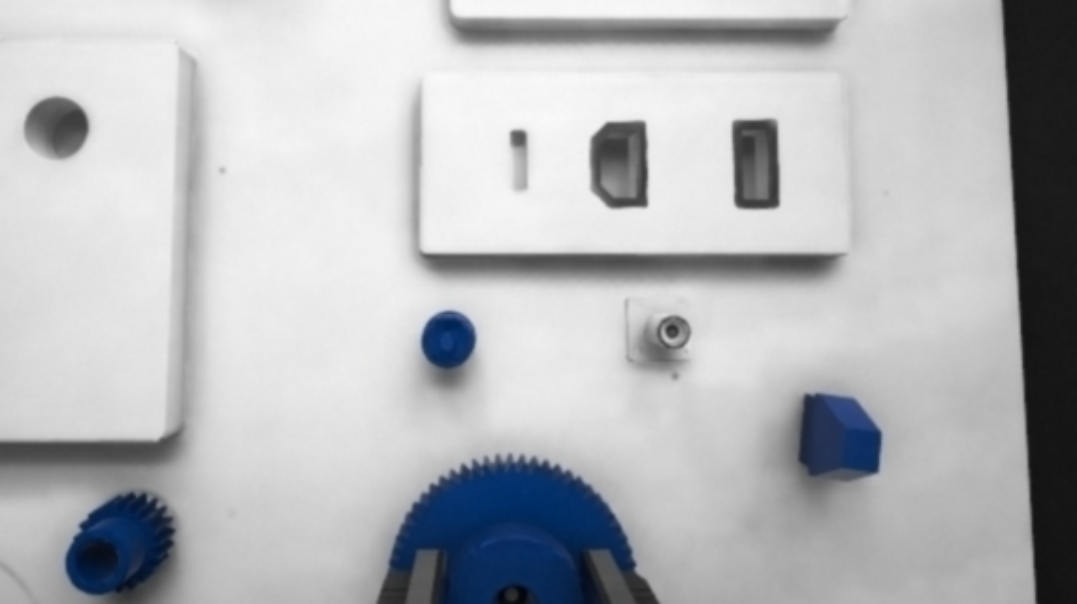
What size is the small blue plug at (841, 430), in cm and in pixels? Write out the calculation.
Actual size ≈ 2.1 cm
Edge pixels: (836, 479), (845, 397)
Apparent size = sqrt((845 - 836)^2 + (479 - 397)^2) = 82 px
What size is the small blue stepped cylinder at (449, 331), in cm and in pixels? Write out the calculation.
Actual size ≈ 1.5 cm
Edge pixels: (449, 310), (449, 368)
Apparent size = 368 - 310 = 58 px
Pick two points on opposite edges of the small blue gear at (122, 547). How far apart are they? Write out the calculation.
Actual size ≈ 2.3 cm
Edge pixels: (88, 513), (150, 575)
Apparent size = sqrt((150 - 88)^2 + (575 - 513)^2) = 88 px
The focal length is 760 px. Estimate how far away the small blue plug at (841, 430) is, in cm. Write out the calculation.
Distance from the camera = focal length * actual size / apparent size = 760 * 2.1 / 82 = 19.5 cm
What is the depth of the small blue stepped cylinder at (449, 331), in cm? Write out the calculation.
Distance from the camera = focal length * actual size / apparent size = 760 * 1.5 / 58 = 19.7 cm
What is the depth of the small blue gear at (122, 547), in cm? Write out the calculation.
Distance from the camera = focal length * actual size / apparent size = 760 * 2.3 / 88 = 19.9 cm
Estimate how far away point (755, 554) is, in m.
0.205
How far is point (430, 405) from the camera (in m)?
0.208
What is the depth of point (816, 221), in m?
0.205
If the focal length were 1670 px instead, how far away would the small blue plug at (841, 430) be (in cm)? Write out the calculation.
Distance from the camera = focal length * actual size / apparent size = 1670 * 2.1 / 82 = 42.8 cm
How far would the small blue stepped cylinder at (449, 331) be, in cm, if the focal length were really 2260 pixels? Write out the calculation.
Distance from the camera = focal length * actual size / apparent size = 2260 * 1.5 / 58 = 58.4 cm
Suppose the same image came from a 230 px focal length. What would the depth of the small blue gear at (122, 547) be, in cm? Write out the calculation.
Distance from the camera = focal length * actual size / apparent size = 230 * 2.3 / 88 = 6.0 cm
